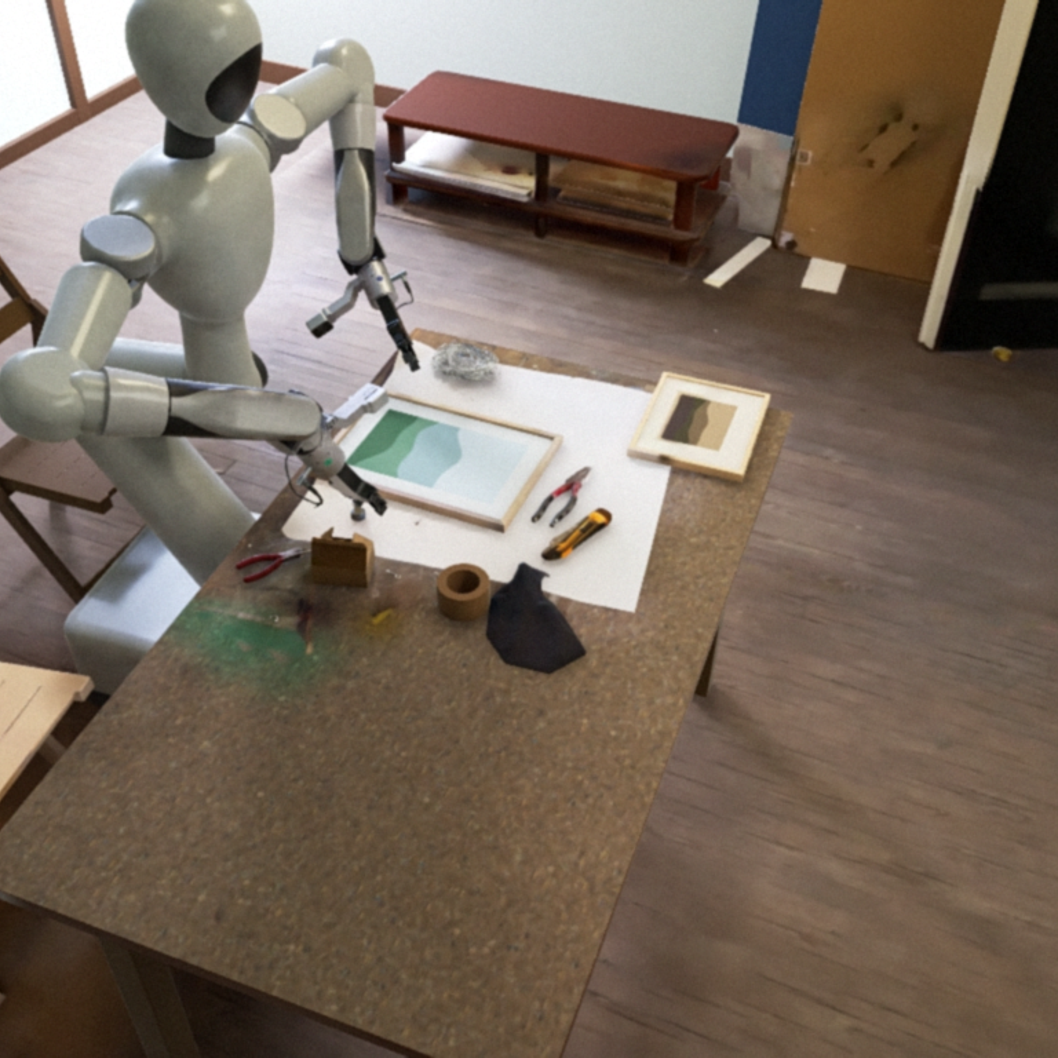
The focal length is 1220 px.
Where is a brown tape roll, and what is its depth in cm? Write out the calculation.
Position in the image: (481, 601)
Opposite edges: (463, 563), (463, 621)
Size in the image = 621 - 563 = 58 px
True size: about 9.5 cm
Distance from the camera = focal length * true size / size in the image = 1220 * 9.5 / 58 = 199.8 cm
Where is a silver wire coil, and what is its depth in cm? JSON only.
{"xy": [444, 353], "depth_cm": 248.2}
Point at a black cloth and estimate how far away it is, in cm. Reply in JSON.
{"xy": [539, 633], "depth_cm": 191.3}
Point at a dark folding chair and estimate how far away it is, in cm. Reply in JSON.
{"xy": [21, 455], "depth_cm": 273.5}
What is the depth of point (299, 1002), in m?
1.466
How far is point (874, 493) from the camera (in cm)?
333.7
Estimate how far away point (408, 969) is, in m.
1.500
